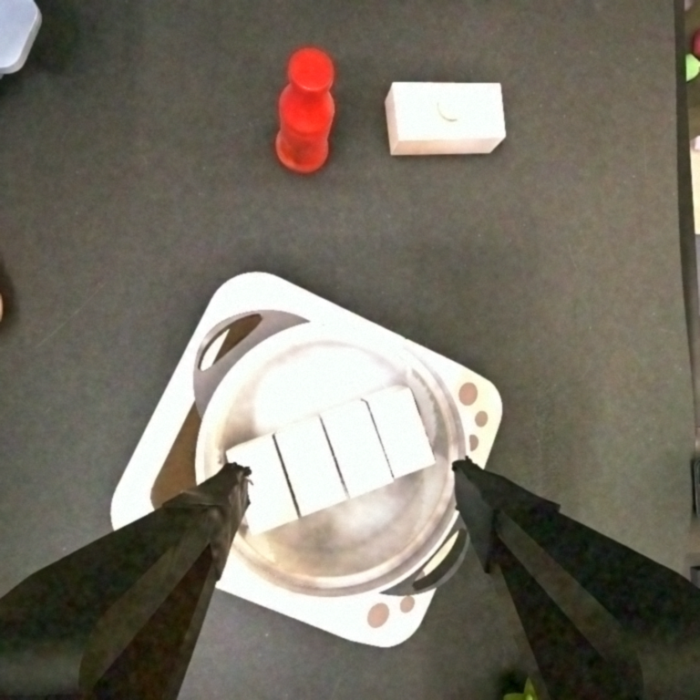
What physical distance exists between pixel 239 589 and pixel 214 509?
5.61 inches

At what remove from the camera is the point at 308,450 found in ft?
0.67

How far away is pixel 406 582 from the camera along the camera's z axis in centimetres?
20.4

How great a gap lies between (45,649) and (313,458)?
0.444 feet

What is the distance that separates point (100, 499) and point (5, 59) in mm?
224

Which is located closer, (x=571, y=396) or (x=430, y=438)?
(x=430, y=438)

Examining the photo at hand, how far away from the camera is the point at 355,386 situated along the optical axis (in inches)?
9.87

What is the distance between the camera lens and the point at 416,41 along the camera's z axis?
313 millimetres

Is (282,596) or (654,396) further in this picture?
(654,396)

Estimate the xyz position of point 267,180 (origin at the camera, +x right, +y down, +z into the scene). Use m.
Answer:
(-0.051, -0.104, 0.290)

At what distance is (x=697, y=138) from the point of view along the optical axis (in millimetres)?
1238

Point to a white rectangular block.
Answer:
(447, 124)

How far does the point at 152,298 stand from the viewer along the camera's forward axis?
0.899 ft

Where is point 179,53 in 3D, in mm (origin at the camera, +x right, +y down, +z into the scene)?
(-104, -180, 287)

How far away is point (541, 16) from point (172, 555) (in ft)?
1.31

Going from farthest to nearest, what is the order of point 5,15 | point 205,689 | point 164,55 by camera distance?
point 164,55 → point 205,689 → point 5,15

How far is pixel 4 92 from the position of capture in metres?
0.27

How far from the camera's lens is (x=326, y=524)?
9.55 inches
